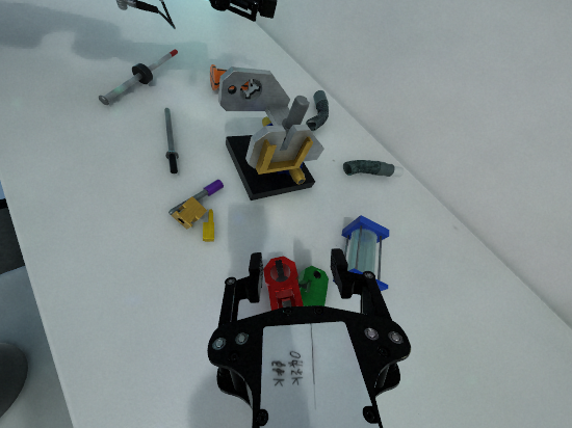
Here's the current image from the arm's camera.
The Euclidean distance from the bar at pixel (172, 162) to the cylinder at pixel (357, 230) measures 267mm.
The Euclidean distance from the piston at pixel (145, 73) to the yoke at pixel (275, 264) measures 365mm.
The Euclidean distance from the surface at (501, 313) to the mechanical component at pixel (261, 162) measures 450mm.
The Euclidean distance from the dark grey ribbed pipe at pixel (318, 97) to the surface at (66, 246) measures 493mm.
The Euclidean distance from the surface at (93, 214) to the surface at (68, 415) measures 552mm.
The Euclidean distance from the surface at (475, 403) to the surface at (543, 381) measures 145mm.
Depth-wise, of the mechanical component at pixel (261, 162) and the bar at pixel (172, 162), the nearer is the mechanical component.
